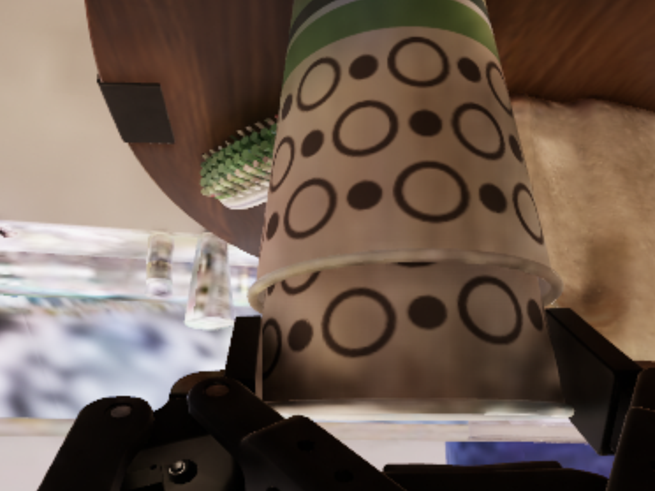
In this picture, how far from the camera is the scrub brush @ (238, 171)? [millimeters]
It's 289 mm away.

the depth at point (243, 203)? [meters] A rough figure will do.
Close to 0.33 m.

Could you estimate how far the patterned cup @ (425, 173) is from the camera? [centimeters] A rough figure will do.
It's 14 cm away.

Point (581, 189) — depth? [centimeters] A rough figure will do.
Point (581, 189) sits about 27 cm away.

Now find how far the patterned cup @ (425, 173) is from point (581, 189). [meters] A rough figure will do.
I get 0.16 m.

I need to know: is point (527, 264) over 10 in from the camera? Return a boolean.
false

